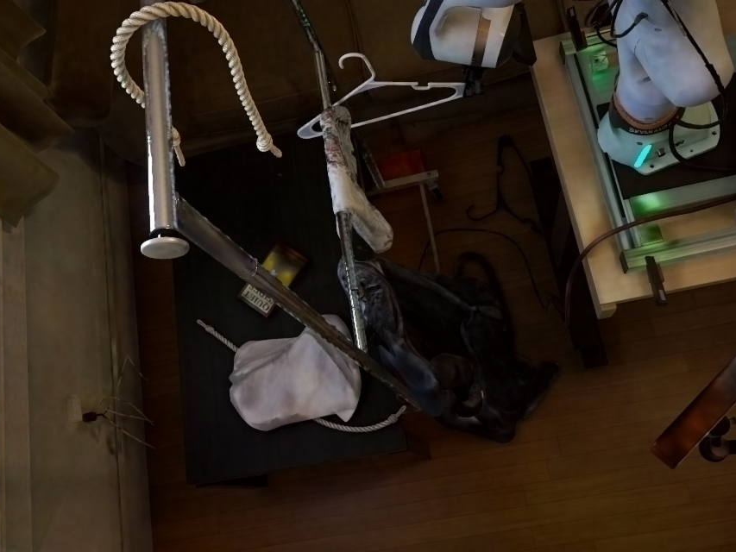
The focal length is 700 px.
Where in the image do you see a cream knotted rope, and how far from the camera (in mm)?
(119, 65), 656 mm

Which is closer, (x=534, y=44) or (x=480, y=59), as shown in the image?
(x=480, y=59)

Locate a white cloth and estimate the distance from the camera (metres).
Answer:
(292, 368), 1.692 metres

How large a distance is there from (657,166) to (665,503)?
1.011 m

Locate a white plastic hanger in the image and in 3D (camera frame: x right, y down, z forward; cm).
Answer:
(369,84), at (0.3, -40.4, 148.0)

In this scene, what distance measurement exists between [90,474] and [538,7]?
1.815m

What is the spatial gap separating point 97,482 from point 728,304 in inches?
74.12

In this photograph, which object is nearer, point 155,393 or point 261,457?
point 261,457

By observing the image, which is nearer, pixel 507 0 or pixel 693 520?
pixel 507 0

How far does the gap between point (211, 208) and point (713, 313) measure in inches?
57.30

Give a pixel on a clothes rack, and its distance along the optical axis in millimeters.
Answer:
(163, 241), 553 millimeters

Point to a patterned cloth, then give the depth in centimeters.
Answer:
[335,146], 144.1 centimeters

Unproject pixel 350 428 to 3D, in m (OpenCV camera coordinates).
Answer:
(-0.041, 0.364, 1.674)

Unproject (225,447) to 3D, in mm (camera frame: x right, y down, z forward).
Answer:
(-354, 426, 1732)

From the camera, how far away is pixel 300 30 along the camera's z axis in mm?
2041

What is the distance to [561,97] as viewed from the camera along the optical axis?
1529mm

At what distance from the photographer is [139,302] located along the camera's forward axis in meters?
2.410

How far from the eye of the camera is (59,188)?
84.65 inches

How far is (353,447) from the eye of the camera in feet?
5.478

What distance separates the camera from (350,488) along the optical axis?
6.848ft

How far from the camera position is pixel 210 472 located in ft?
5.647

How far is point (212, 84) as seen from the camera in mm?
2045
